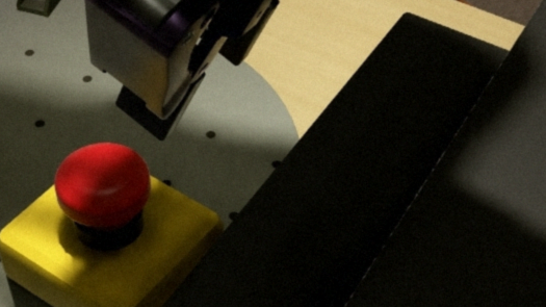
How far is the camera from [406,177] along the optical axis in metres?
0.44

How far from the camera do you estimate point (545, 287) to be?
36.8cm

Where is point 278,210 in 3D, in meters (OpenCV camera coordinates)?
(0.002, 0.022, 0.426)

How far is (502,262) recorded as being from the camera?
1.230 ft

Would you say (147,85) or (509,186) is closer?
(147,85)

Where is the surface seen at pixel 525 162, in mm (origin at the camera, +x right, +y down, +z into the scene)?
(92, 3, 406)

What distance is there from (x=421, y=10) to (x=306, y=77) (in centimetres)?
9.2

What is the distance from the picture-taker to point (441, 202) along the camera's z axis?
15.47 inches

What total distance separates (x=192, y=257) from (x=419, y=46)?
13.4 cm

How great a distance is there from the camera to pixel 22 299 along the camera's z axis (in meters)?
0.49

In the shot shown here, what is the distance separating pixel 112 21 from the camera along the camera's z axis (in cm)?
28.3

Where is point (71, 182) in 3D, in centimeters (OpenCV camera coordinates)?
(-7.9, 1.1, 44.4)

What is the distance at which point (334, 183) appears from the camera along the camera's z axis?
435 mm

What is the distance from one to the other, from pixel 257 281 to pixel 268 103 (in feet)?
0.71

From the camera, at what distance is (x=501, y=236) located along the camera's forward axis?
38.3 centimetres

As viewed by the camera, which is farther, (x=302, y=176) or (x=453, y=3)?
(x=453, y=3)

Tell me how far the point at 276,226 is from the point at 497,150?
0.09 m

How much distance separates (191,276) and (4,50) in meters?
0.28

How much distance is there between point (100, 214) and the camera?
440mm

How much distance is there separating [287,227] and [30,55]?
26.7 centimetres

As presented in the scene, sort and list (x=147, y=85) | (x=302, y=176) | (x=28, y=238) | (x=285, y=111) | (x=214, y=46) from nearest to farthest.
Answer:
1. (x=147, y=85)
2. (x=214, y=46)
3. (x=302, y=176)
4. (x=28, y=238)
5. (x=285, y=111)

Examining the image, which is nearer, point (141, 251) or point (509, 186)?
point (509, 186)

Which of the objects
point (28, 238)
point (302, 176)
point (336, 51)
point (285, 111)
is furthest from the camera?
point (336, 51)
